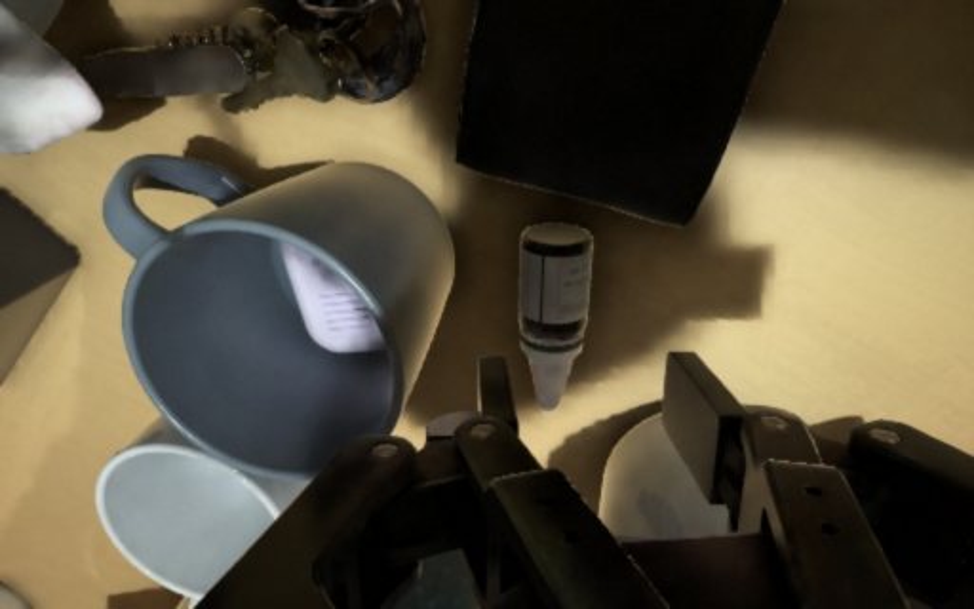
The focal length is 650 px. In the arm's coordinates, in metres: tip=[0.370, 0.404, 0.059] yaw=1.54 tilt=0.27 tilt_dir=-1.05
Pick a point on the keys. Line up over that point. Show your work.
Keys: at (250, 33)
Spot straight below the gripper: (596, 257)
Gap right in the image ≈ -0.128 m
Gap up in the image ≈ 0.079 m
Image right, in the arm's axes = (cos(yaw), sin(yaw)) = (cos(1.54), sin(1.54)) = (0.031, 1.000)
Image up, in the arm's axes = (-sin(yaw), cos(yaw)) = (-1.000, 0.031)
Move = gap right × image right + gap up × image up = -0.128 × (0.031, 1.000) + 0.079 × (-1.000, 0.031) = (-0.083, -0.126) m
New position = tip + move = (0.370, 0.404) + (-0.083, -0.126) = (0.287, 0.278) m
Length of the move = √((-0.083)² + (-0.126)²) = 0.151 m
Lined up to begin with (within 0.02 m)? 0.151 ≥ 0.02, so no
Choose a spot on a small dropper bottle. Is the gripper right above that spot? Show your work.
Small dropper bottle: at (562, 301)
Spot straight below the gripper: (596, 257)
Gap right in the image ≈ -0.011 m
Gap up in the image ≈ -0.007 m
Image right, in the arm's axes = (cos(yaw), sin(yaw)) = (cos(1.54), sin(1.54)) = (0.031, 1.000)
Image up, in the arm's axes = (-sin(yaw), cos(yaw)) = (-1.000, 0.031)
Move = gap right × image right + gap up × image up = -0.011 × (0.031, 1.000) + (-0.007) × (-1.000, 0.031) = (0.007, -0.011) m
New position = tip + move = (0.370, 0.404) + (0.007, -0.011) = (0.377, 0.393) m
Length of the move = √(0.007² + (-0.011)²) = 0.013 m
Lined up (within 0.02 m)? 0.013 < 0.02, so yes
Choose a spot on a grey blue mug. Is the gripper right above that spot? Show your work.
Grey blue mug: at (215, 309)
Spot straight below the gripper: (596, 257)
Gap right in the image ≈ -0.133 m
Gap up in the image ≈ -0.009 m
Image right, in the arm's axes = (cos(yaw), sin(yaw)) = (cos(1.54), sin(1.54)) = (0.031, 1.000)
Image up, in the arm's axes = (-sin(yaw), cos(yaw)) = (-1.000, 0.031)
Move = gap right × image right + gap up × image up = -0.133 × (0.031, 1.000) + (-0.009) × (-1.000, 0.031) = (0.005, -0.133) m
New position = tip + move = (0.370, 0.404) + (0.005, -0.133) = (0.375, 0.271) m
Length of the move = √(0.005² + (-0.133)²) = 0.133 m
Lined up (within 0.02 m)? 0.133 ≥ 0.02, so no
